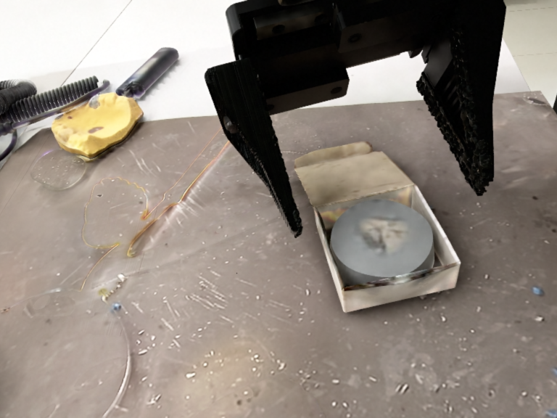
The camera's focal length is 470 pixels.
Q1. Say which is nearer to the lens: the open cardboard box at (330, 181) or point (385, 30).
A1. point (385, 30)

Q2. Tell me the distance between point (385, 30) and the open cardboard box at (330, 181). Answer in millimeters.
A2. 82 millimetres

Q3. Is it the case that point (436, 308) lies farther from the camera than point (31, 25)? (yes/no)
A3. no

